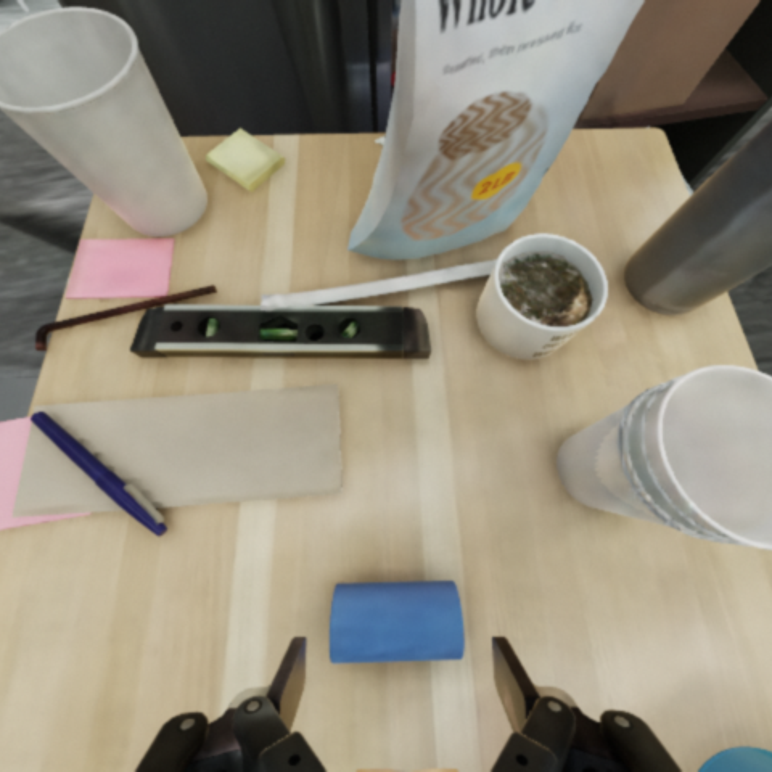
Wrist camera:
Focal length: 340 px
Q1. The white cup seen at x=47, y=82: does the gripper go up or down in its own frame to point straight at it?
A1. Move up.

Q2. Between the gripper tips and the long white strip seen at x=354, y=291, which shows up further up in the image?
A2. In the image, the long white strip seen at x=354, y=291 appears further up.

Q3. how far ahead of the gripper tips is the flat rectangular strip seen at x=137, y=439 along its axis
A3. Still 78 mm.

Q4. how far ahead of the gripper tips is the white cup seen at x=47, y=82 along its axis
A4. Still 40 mm.

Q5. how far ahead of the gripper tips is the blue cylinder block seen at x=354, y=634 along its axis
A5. Still 23 mm.

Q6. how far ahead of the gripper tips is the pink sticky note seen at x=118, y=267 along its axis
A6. Still 109 mm.

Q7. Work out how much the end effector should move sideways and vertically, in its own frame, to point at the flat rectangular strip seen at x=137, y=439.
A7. Shift 195 mm left and 97 mm up.

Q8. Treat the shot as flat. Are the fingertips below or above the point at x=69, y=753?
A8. The fingertips appear above the point at x=69, y=753 in the shot.

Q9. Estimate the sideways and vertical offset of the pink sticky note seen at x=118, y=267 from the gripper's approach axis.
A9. Move 248 mm left and 249 mm up.

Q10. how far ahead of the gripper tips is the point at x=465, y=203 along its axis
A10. Still 39 mm.

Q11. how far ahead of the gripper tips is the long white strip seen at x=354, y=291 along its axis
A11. Still 90 mm.

